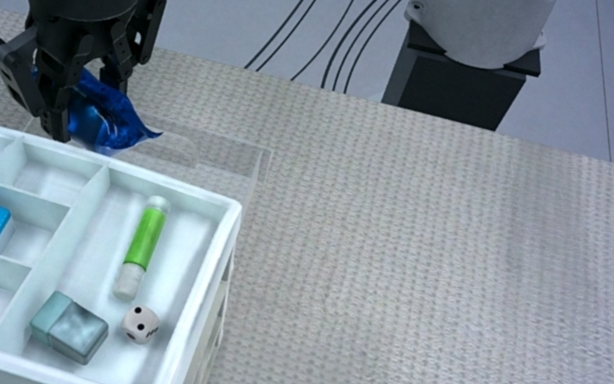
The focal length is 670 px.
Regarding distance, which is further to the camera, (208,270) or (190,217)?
(190,217)

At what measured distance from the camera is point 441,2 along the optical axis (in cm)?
83.3

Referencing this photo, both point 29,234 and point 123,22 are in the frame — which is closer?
point 29,234

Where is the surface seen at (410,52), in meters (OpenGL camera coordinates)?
(0.139, 0.188, -0.915)

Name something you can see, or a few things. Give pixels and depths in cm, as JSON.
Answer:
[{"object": "teal box", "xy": [59, 323], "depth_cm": 35.3}, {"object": "white die", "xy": [142, 332], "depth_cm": 36.6}, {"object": "green cylinder", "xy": [136, 272], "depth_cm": 38.9}]

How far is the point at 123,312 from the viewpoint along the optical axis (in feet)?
1.271

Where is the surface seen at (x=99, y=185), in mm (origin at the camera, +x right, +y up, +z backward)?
(-130, 4, -415)

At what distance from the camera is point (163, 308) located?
393 mm

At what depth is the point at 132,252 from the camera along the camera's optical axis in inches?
15.56

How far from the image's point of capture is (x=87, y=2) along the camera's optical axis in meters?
0.409

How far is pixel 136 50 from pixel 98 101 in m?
0.053

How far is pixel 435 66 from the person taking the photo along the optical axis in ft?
2.826

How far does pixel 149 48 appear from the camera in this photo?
521 mm

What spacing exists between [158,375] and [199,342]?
0.131 meters

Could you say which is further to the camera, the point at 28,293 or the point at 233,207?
the point at 233,207

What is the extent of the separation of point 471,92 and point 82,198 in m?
0.620

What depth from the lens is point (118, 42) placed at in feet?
1.569

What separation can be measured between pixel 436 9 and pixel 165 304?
1.932ft
